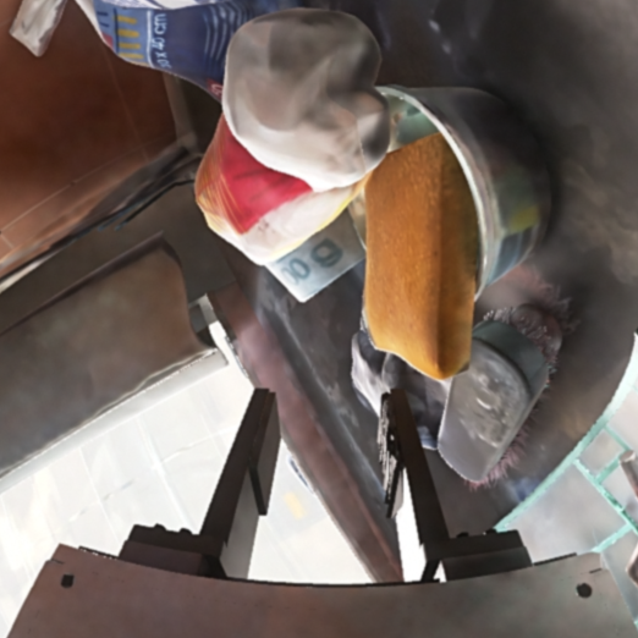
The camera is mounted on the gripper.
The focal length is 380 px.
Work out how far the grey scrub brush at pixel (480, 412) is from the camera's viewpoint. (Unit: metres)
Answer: roughly 0.220 m
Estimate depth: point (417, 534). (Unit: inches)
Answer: roughly 3.4 in
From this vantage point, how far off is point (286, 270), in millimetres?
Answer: roughly 275 mm
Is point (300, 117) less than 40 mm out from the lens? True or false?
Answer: false
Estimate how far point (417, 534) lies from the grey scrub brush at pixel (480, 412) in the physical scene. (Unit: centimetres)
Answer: roughly 15.5 cm
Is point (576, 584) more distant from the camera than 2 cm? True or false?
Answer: true
